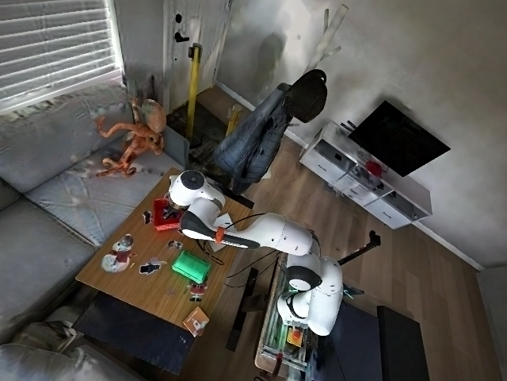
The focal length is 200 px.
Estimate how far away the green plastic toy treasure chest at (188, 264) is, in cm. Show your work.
Physical size ≈ 13.5 cm
Edges: (176, 258), (206, 274)
Size in pixels = √((206 − 176)² + (274 − 258)²) = 34 px
Distance from the camera = focal length × physical size / size in pixels = 200 × 13.5 / 34 = 79.4 cm
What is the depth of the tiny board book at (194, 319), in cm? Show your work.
Physical size ≈ 7.2 cm
Edges: (189, 314), (202, 327)
Size in pixels = √((202 − 189)² + (327 − 314)²) = 18 px
Distance from the camera = focal length × physical size / size in pixels = 200 × 7.2 / 18 = 80.0 cm
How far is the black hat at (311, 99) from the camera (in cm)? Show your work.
Physical size ≈ 19.0 cm
Edges: (294, 83), (322, 110)
Size in pixels = √((322 − 294)² + (110 − 83)²) = 39 px
Distance from the camera = focal length × physical size / size in pixels = 200 × 19.0 / 39 = 97.4 cm
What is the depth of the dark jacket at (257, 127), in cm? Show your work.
Physical size ≈ 30.0 cm
Edges: (245, 117), (279, 148)
Size in pixels = √((279 − 245)² + (148 − 117)²) = 46 px
Distance from the camera = focal length × physical size / size in pixels = 200 × 30.0 / 46 = 130.4 cm
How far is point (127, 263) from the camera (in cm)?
79.6
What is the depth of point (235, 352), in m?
1.545
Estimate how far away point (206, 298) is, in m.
0.834
